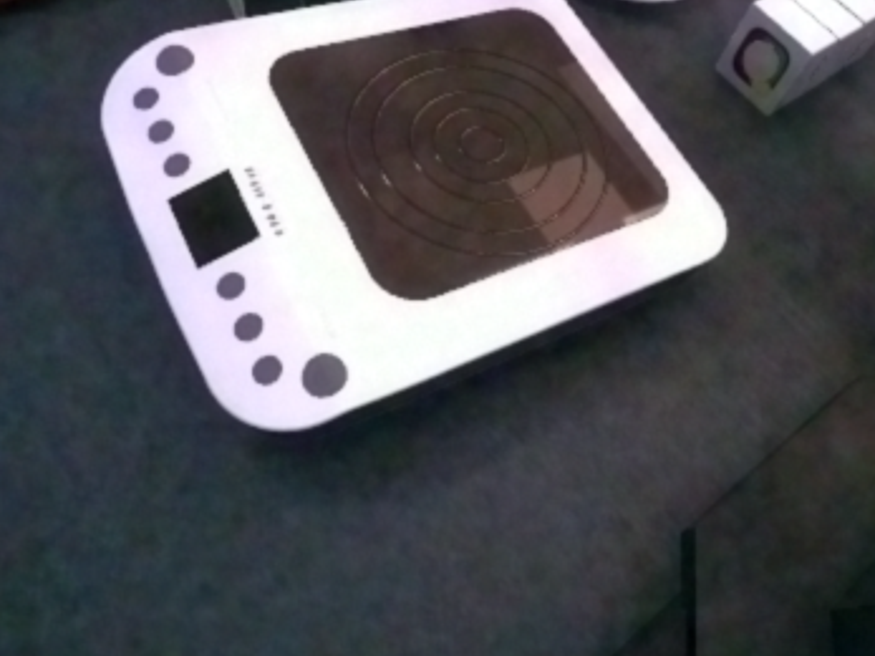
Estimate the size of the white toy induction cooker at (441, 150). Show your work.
Actual size ≈ 18.1 cm
Endpoints: (156, 274), (619, 74)
Apparent size = √((619 − 156)² + (274 − 74)²) = 504 px
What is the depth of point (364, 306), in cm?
19.3
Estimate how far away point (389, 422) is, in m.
0.215
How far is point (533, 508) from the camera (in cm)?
21.2
